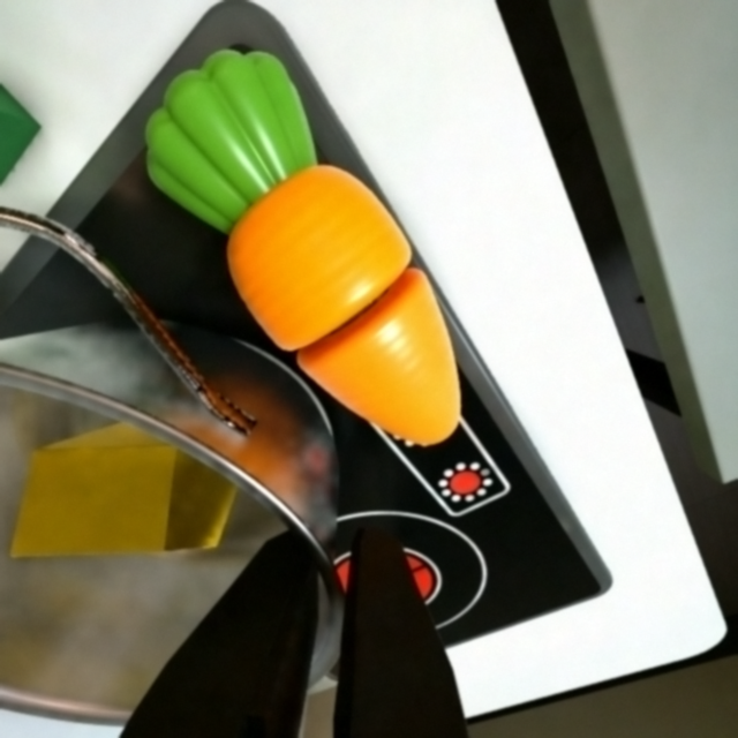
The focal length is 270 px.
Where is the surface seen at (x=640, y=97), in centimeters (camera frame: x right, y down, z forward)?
(15.6, -15.6, 15.5)

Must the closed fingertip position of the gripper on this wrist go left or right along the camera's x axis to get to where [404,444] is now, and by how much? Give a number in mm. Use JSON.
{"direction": "right", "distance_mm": 22}

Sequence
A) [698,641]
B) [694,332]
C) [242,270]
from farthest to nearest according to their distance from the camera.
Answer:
[694,332]
[698,641]
[242,270]

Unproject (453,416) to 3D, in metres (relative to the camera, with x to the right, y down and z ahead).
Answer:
(0.022, 0.012, 0.070)

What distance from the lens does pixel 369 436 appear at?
0.339 feet

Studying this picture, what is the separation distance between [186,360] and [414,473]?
0.09 m

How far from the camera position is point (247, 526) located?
0.397 feet

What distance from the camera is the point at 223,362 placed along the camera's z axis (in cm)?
6.5

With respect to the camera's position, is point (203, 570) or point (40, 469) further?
point (203, 570)

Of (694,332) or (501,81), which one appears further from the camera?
(694,332)

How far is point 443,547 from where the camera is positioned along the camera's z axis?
12.9cm

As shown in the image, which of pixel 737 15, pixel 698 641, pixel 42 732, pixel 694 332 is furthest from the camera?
pixel 694 332

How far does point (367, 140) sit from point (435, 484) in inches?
4.73

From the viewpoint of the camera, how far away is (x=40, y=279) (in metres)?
0.08

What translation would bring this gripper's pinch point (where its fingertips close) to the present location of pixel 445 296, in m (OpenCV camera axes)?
(0.033, -0.073, 0.016)

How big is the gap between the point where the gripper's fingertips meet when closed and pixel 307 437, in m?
0.03

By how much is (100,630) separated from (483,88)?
7.91 inches

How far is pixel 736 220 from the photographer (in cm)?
18.0

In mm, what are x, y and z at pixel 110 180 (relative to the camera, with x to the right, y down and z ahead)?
(-69, -50, 71)

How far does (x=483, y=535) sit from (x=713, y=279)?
0.823 ft

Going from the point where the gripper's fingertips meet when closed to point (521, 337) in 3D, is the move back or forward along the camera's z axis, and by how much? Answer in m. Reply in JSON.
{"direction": "forward", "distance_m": 0.022}

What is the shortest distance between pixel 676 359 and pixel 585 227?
489 millimetres

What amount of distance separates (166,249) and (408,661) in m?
0.11

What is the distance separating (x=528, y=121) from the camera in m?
0.07

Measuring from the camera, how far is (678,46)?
5.77 inches

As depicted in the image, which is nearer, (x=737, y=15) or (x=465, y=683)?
(x=737, y=15)

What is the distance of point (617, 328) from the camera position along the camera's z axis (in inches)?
25.90
